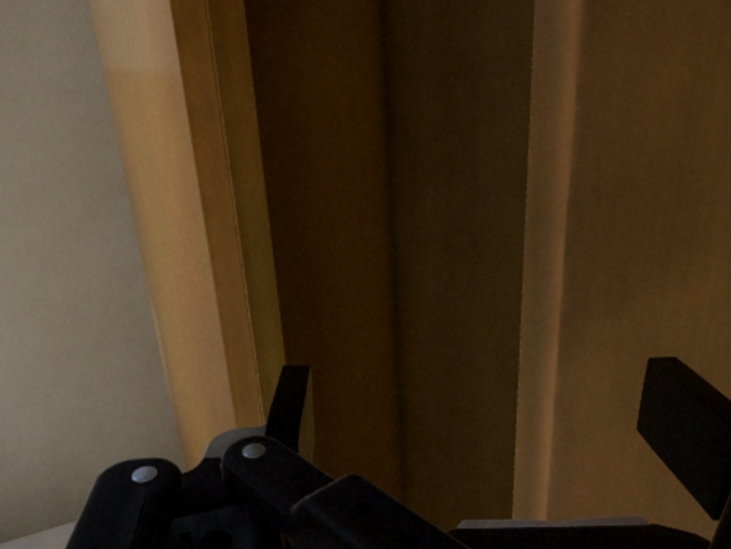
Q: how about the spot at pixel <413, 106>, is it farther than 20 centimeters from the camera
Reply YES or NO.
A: YES
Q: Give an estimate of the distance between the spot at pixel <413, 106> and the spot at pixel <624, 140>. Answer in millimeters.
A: 422 millimeters
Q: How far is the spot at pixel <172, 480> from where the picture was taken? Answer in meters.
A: 0.101 meters
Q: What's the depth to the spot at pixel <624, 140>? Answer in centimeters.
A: 17.0 centimeters
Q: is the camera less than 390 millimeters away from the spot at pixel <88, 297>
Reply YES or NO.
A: NO
